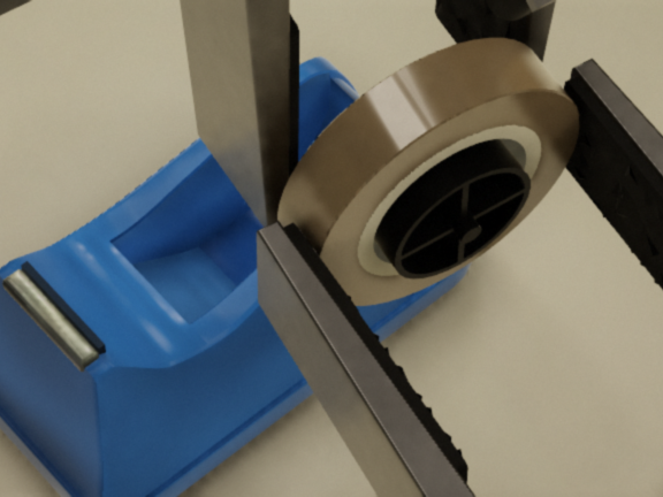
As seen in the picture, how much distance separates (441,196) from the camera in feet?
1.328

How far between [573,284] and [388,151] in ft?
0.501

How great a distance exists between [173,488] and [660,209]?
138 mm

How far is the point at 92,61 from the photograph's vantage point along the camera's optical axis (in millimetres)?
568

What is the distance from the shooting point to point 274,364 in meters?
0.508

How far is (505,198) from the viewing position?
0.419 metres

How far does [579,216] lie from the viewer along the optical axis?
1.800 ft

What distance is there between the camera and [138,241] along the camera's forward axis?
51.2 centimetres

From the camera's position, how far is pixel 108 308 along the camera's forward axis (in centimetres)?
49.3

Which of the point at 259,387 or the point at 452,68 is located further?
the point at 259,387

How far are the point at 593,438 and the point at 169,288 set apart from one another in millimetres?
92

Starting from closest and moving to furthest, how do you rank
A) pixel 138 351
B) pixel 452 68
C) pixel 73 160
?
1. pixel 452 68
2. pixel 138 351
3. pixel 73 160

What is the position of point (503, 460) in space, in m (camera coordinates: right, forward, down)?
(0.035, 0.518, 0.043)

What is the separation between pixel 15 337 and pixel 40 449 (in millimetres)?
27

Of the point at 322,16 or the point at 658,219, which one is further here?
the point at 322,16

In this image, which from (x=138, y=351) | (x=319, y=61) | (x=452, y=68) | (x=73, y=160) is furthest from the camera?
(x=73, y=160)

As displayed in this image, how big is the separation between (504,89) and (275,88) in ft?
0.126

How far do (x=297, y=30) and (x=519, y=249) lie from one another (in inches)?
6.89

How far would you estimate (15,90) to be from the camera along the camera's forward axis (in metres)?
0.563

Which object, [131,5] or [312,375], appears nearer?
[312,375]

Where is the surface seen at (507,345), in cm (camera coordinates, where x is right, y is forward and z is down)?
(3.7, 53.2, 2.0)

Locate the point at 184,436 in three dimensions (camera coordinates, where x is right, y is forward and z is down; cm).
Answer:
(-2.9, 50.1, 3.7)

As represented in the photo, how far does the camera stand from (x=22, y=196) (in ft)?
1.802
